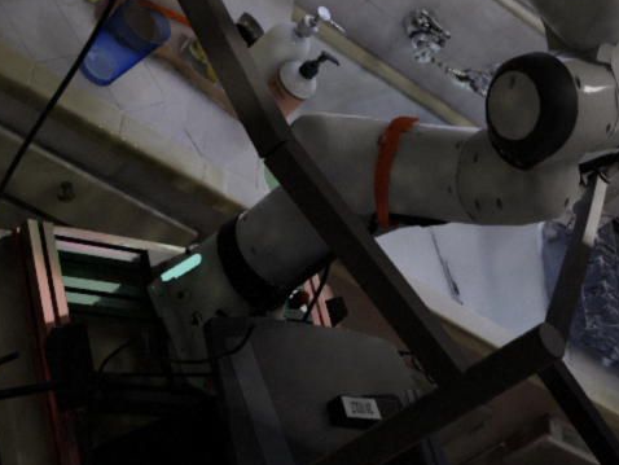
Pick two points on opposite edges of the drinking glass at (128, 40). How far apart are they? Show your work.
Actual size ≈ 15.3 cm
Opposite edges: (93, 83), (157, 5)
Size in pixels = √((157 - 93)² + (83 - 5)²) = 101 px
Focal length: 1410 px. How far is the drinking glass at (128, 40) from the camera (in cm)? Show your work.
Distance = focal length · actual size / size in pixels = 1410 · 15.3 / 101 = 213.6 cm
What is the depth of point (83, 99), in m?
2.095
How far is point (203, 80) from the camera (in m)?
2.303
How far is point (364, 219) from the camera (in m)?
1.725
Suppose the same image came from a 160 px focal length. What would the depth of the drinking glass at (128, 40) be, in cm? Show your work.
Distance = focal length · actual size / size in pixels = 160 · 15.3 / 101 = 24.2 cm
